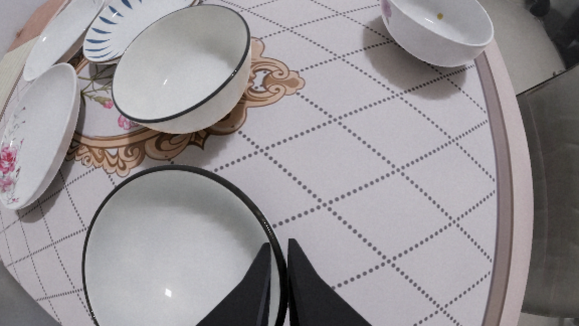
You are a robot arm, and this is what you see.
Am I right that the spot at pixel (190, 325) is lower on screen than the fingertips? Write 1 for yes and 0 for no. 1
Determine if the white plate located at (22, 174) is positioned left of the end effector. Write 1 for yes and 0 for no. 1
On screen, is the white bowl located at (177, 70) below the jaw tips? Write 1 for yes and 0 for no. 0
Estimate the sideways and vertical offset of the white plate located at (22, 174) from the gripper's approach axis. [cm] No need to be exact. left: 35 centimeters, down: 3 centimeters
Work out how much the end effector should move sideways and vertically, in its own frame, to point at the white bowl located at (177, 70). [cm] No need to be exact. left: 10 centimeters, up: 7 centimeters
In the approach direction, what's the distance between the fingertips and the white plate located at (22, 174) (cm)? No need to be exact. roughly 11 centimeters
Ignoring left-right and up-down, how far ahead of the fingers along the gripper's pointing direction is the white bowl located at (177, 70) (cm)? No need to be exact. roughly 15 centimeters
